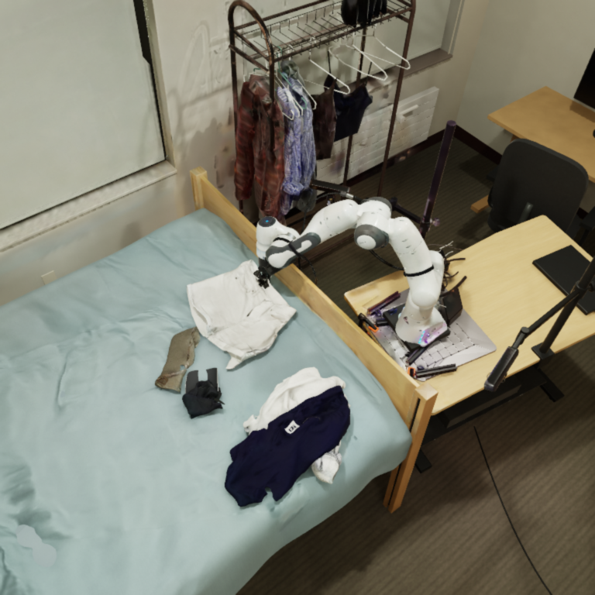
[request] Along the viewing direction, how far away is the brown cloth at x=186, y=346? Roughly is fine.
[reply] about 2.5m
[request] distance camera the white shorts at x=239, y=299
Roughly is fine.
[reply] about 2.6m
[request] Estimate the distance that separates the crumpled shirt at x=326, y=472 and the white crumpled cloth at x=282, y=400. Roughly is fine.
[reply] about 0.3m
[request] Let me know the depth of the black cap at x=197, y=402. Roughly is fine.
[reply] about 2.3m
